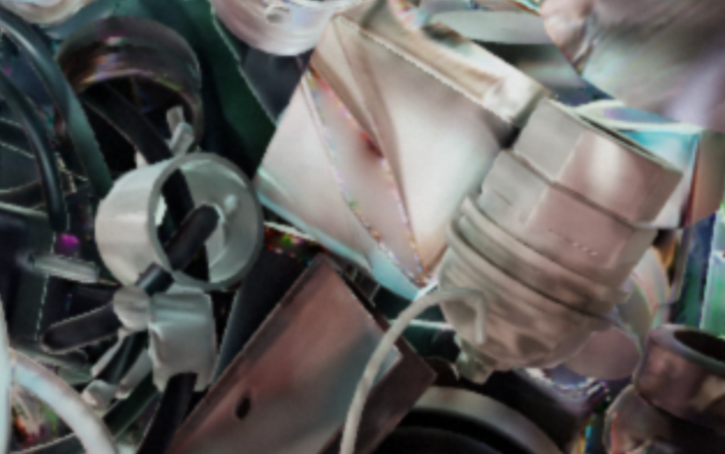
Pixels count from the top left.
Can you tell me whether the dark cylindrical fitting seen at (707, 383) or the point at (244, 116) is closer to the camera?
(A) the dark cylindrical fitting seen at (707, 383)
(B) the point at (244, 116)

A

110 millimeters: is the point at (515, 404) farther than that from the camera?
(A) No
(B) Yes

B

How far does the point at (1, 15) lie from the point of view of this shot?
(A) 115 millimeters
(B) 352 millimeters
(C) 201 millimeters
(D) 617 millimeters

C

Checking: how far is the dark cylindrical fitting seen at (707, 383) from the point at (371, 3)?
(A) 205 millimeters
(B) 21 millimeters
(C) 95 millimeters
(D) 44 millimeters

C

At what distance from the camera does the point at (450, 195) appear?
(A) 857 millimeters
(B) 183 millimeters
(C) 396 millimeters

B

What is the distance between the camera and the point at (524, 371)?
(A) 205 millimeters
(B) 367 millimeters

A

What depth would a depth sensor at the camera report for the point at (682, 251)?
(A) 384 millimeters
(B) 192 millimeters

B

The point at (371, 3) — depth?
(A) 394 millimeters
(B) 45 millimeters
(C) 92 millimeters
(D) 190 millimeters

D

